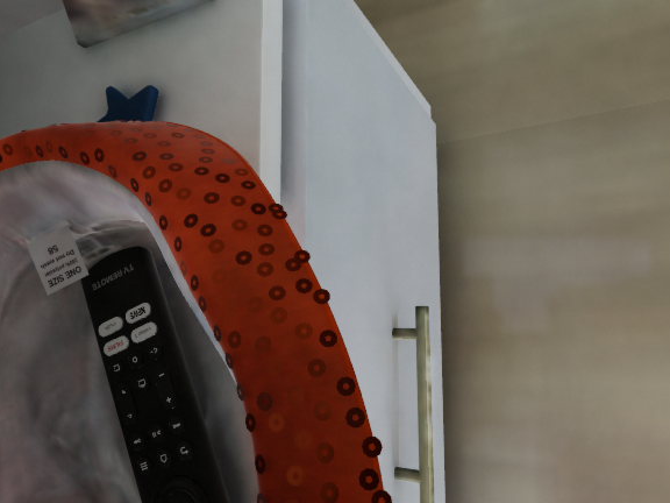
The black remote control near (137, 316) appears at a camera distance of 0.217 m.
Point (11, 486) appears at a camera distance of 0.211 m.
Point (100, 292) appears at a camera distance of 0.226 m.
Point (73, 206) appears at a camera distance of 0.192 m.
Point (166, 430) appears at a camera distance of 0.207 m.
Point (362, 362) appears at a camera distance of 0.300 m.
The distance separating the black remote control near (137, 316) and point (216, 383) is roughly 0.047 m.
